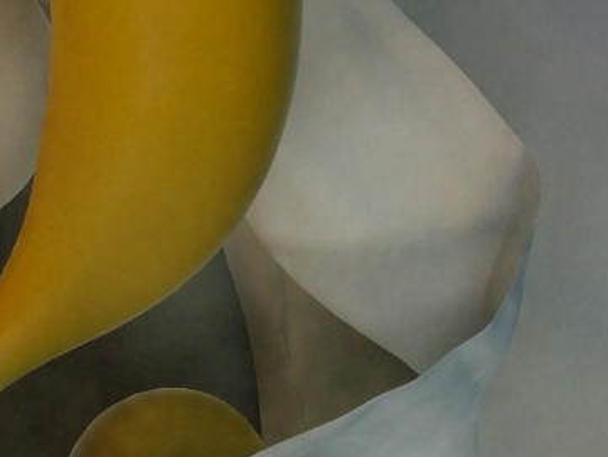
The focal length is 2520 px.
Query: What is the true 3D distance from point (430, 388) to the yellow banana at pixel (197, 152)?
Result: Roughly 3.8 inches
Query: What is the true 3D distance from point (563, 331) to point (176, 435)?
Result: Roughly 4.8 inches
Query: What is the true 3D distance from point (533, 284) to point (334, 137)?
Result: Roughly 5.3 inches
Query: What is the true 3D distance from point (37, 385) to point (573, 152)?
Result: Roughly 5.4 inches
